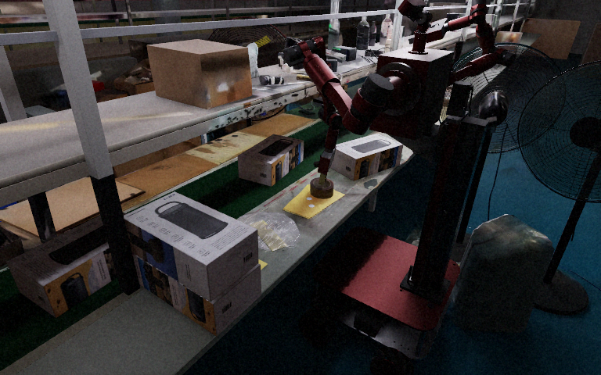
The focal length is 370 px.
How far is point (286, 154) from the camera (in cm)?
183.7
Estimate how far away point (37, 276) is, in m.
1.02
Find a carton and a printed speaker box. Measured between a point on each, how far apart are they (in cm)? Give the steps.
Carton: at (207, 73), depth ≈ 123.4 cm
Printed speaker box: at (170, 226), depth ≈ 101.8 cm
Difference in the image plane ≈ 49.6 cm
Depth difference = 123.4 - 101.8 = 21.6 cm
Straight-line distance = √(difference in the image plane² + depth difference²) = √(49.6² + 21.6²) = 54.1 cm
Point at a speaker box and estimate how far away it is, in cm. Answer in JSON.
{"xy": [367, 157], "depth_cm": 181.9}
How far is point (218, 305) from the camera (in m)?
0.96
